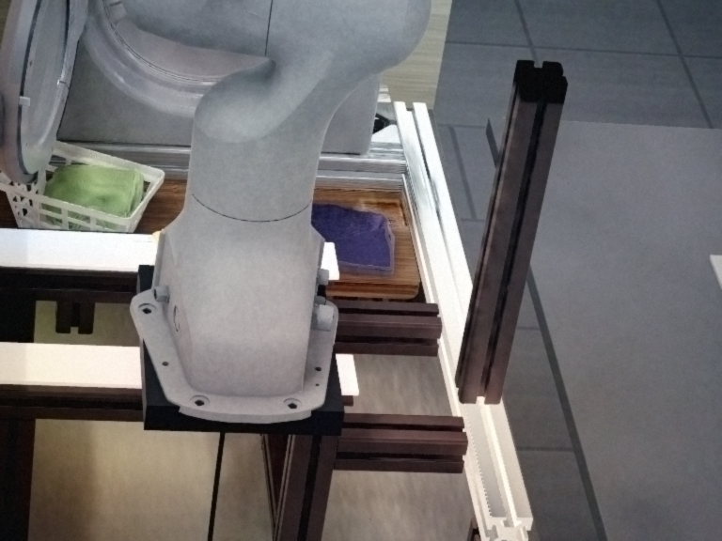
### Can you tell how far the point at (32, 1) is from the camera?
Approximately 214 centimeters.

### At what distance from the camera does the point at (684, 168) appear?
Approximately 291 centimeters.

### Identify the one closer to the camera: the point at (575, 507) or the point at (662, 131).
The point at (662, 131).

